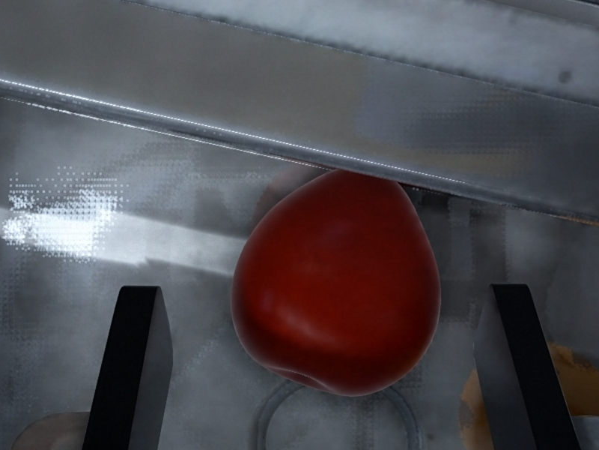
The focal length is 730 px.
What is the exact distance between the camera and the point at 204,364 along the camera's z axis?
0.177 meters

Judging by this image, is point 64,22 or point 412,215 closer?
point 64,22

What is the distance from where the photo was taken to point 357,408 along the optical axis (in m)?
0.182

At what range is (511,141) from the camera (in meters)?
0.096

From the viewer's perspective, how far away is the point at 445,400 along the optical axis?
179 millimetres

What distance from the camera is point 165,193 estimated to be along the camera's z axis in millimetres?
167

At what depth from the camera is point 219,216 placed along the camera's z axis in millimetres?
168

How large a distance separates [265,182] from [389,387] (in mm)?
59

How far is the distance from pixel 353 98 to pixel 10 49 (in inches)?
1.75

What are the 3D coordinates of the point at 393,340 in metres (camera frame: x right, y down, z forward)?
(0.017, 0.021, 0.134)

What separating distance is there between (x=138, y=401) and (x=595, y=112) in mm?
79

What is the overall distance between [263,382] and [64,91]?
0.103 metres

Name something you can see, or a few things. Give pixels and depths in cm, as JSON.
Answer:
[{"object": "red tomato", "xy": [311, 268], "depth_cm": 13.1}]

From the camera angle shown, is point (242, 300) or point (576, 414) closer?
point (242, 300)

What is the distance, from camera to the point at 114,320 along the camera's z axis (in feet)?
0.400

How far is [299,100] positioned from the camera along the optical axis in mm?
95

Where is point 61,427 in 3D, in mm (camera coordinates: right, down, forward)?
(-37, 31, 112)

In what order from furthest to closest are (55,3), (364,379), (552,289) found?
(552,289) → (364,379) → (55,3)
